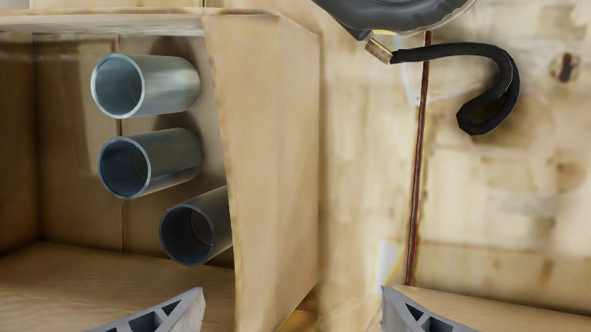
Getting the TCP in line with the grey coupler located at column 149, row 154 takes 6.4 cm to the left and 0.3 cm up.
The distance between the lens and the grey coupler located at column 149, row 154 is 25.6 cm.
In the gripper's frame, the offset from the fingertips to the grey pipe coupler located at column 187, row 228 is 5.1 cm to the left, 3.5 cm down and 15.2 cm forward.
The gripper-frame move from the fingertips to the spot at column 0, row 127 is 15.6 cm to the left, 0.4 cm up and 19.5 cm forward.
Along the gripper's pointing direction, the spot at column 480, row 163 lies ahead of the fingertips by 14.3 cm.
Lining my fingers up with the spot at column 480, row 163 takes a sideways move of 8.1 cm to the right.
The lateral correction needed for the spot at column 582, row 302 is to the right.
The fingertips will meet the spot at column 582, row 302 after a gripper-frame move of 12.3 cm to the right, 5.8 cm down and 12.3 cm forward.
